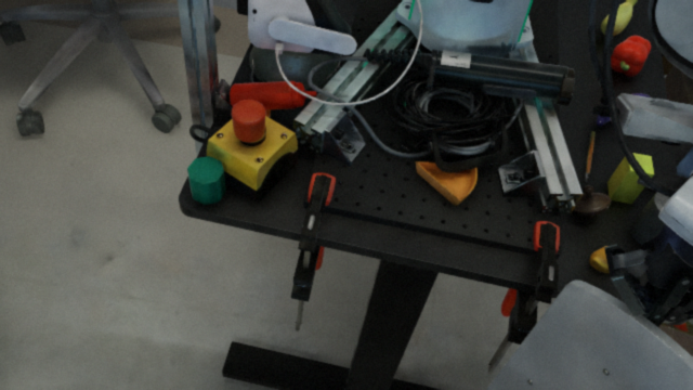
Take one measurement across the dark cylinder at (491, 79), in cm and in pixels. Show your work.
Physical span ≈ 4.5 cm
Edge pixels: (489, 94), (494, 57)
Apparent span = sqrt((494 - 489)^2 + (94 - 57)^2) = 37 px
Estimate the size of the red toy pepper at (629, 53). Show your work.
Physical span ≈ 5.8 cm
Edge pixels: (621, 72), (638, 35)
Apparent span = sqrt((638 - 621)^2 + (72 - 35)^2) = 41 px
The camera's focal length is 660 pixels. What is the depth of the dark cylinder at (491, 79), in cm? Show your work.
Depth = focal length * physical span / apparent span = 660 * 4.5 / 37 = 80.3 cm
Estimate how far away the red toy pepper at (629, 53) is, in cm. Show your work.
Depth = focal length * physical span / apparent span = 660 * 5.8 / 41 = 93.4 cm
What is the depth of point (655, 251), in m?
0.507
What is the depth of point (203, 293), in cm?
148.3
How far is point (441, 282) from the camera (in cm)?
155.8
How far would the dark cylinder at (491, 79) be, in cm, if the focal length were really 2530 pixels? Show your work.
Depth = focal length * physical span / apparent span = 2530 * 4.5 / 37 = 307.7 cm
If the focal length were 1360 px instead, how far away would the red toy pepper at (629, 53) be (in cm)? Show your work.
Depth = focal length * physical span / apparent span = 1360 * 5.8 / 41 = 192.4 cm
